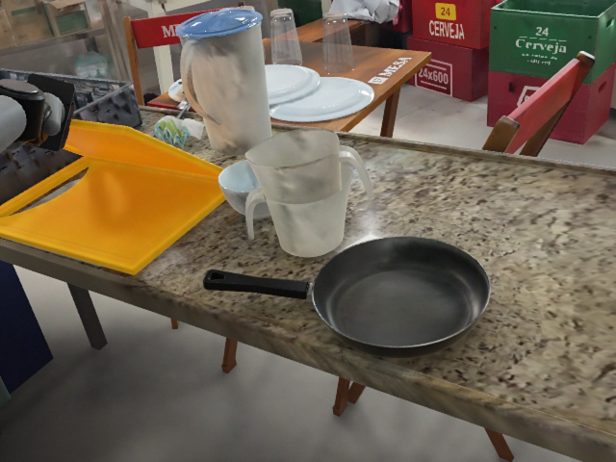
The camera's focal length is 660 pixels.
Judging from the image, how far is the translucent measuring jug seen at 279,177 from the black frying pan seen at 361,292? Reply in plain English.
Close to 20 cm.
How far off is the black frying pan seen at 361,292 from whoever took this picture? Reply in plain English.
Maybe 92 cm.
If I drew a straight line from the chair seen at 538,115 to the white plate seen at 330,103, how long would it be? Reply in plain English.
My estimate is 44 cm.
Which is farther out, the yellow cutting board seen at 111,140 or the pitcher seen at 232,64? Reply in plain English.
The pitcher is further away.
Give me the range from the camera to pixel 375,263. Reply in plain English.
Maybe 96 cm.
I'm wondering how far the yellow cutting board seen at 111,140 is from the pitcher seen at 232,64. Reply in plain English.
My estimate is 30 cm.
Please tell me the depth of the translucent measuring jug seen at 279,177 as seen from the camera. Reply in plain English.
The depth is 92 cm.
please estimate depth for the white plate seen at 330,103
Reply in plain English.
Approximately 149 cm.
